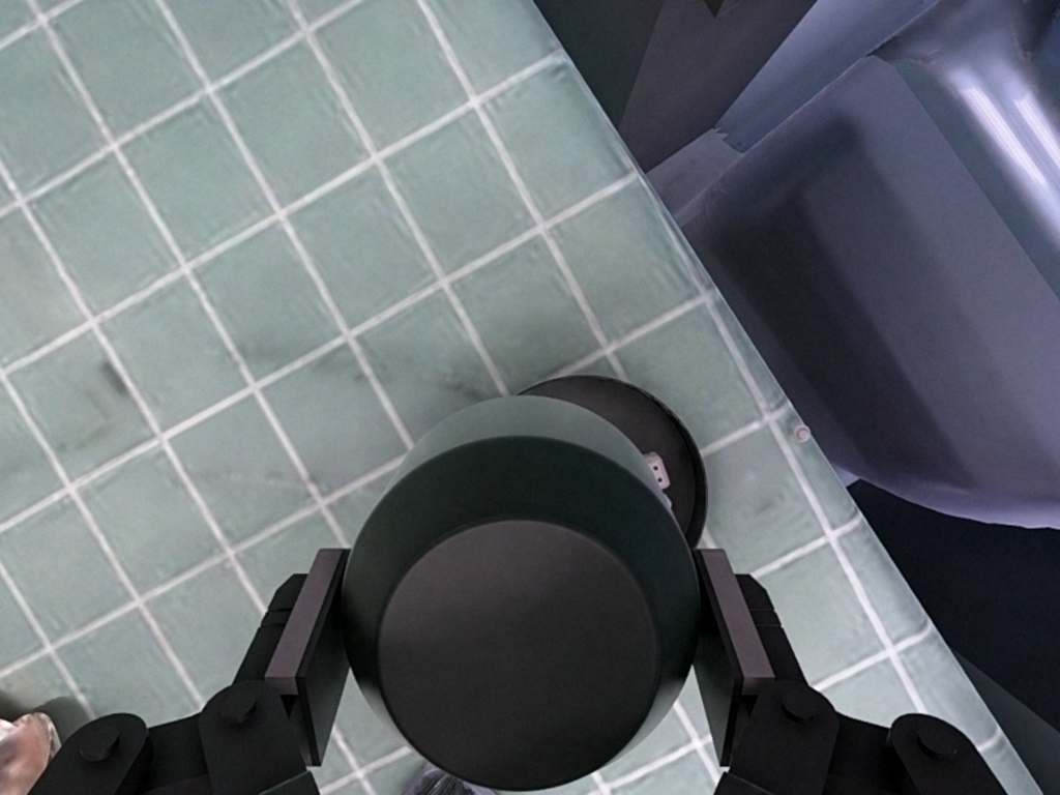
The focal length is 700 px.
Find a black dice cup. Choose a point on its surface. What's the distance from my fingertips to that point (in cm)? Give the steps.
Where the fingertips would meet: pixel (522, 578), depth: about 15.5 cm
Black dice cup: pixel (465, 626), depth: about 11.8 cm
Ahead = object depth - fingertip depth = 11.8 - 15.5 = -3.7 cm
Right of the fingertips: about -0.9 cm
Down from the fingertips: about -0.1 cm
Total distance = sqrt(ahead^2 + right^2 + down^2) = sqrt((-3.7)^2 + (-0.9)^2 + (-0.1)^2) = 3.8 cm
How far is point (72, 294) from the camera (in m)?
0.248
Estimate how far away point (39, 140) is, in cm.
24.3
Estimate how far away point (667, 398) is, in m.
0.246
